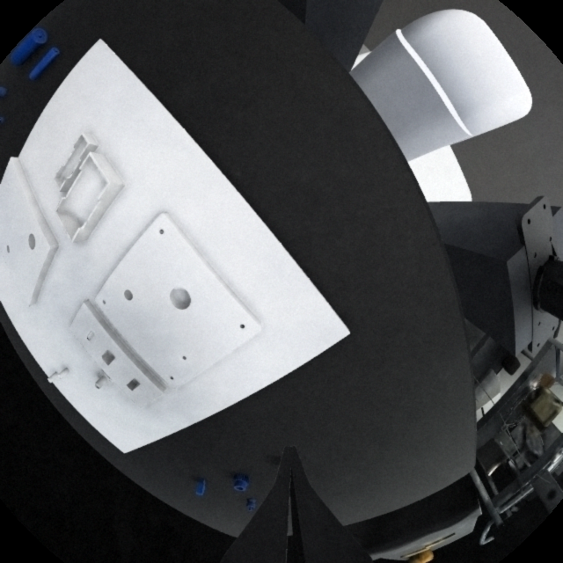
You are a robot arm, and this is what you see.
Query: Tell me the distance between the point at (421, 230) and the white task board near (104, 172).
[A] 114.5 cm [B] 52.7 cm [C] 24.3 cm [D] 248.5 cm
Result: C
Query: Tell me the distance between the point at (308, 476) and the point at (235, 526).
[A] 32.4 cm [B] 63.8 cm [C] 125.7 cm [D] 247.7 cm
Result: A
Query: Tell me the distance between the point at (531, 333) and the point at (84, 425).
[A] 108.4 cm [B] 176.3 cm [C] 66.6 cm
Result: C
Query: Tell me the distance between the point at (120, 439) and the point at (455, 423).
[A] 93.9 cm [B] 22.5 cm [C] 45.9 cm [D] 191.9 cm
Result: C
Query: Which one's nearer, the white task board near (104, 172) or the point at (531, 333)?
[A] the point at (531, 333) [B] the white task board near (104, 172)
Result: B
Query: Estimate depth: the point at (235, 526).
[A] 93.5 cm [B] 33.9 cm [C] 66.6 cm [D] 47.5 cm
Result: B
Query: How far from the camera would you say the point at (120, 439) is?
[A] 24.7 cm [B] 15.9 cm
Result: A
Query: Which is the far one, the point at (455, 423) or the point at (421, 230)?
[A] the point at (421, 230) [B] the point at (455, 423)
Result: B
